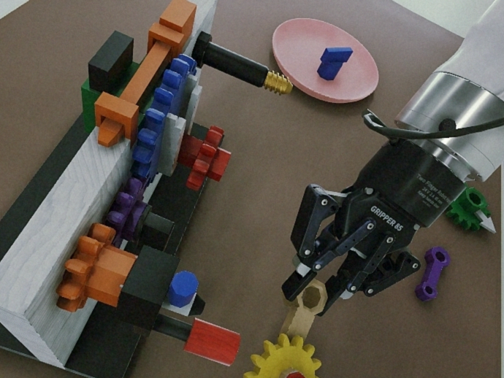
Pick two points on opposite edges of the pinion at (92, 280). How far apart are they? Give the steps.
True size ~ 5.4 cm
Opposite edges: (81, 308), (114, 229)
Size in pixels = sqrt((114 - 81)**2 + (308 - 229)**2) = 86 px
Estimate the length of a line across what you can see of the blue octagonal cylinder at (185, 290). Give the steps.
True size ~ 1.5 cm
Opposite edges: (171, 285), (194, 294)
Size in pixels = sqrt((194 - 171)**2 + (294 - 285)**2) = 25 px
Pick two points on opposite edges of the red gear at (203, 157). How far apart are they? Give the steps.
True size ~ 3.9 cm
Opposite edges: (182, 164), (226, 150)
Size in pixels = sqrt((226 - 182)**2 + (164 - 150)**2) = 46 px
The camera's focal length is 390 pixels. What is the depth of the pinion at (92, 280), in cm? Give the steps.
Depth = focal length * true size / size in pixels = 390 * 5.4 / 86 = 24.5 cm
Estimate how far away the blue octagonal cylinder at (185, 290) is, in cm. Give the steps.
Depth = focal length * true size / size in pixels = 390 * 1.5 / 25 = 23.4 cm
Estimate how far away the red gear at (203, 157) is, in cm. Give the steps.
Depth = focal length * true size / size in pixels = 390 * 3.9 / 46 = 33.1 cm
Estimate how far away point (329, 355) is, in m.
0.430
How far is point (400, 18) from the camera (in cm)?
85.7
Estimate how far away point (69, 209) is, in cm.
22.2
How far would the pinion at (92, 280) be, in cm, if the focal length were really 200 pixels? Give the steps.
Depth = focal length * true size / size in pixels = 200 * 5.4 / 86 = 12.6 cm
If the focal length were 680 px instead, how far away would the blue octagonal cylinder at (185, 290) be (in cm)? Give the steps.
Depth = focal length * true size / size in pixels = 680 * 1.5 / 25 = 40.8 cm
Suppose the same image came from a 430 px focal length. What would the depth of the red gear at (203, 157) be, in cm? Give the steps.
Depth = focal length * true size / size in pixels = 430 * 3.9 / 46 = 36.5 cm
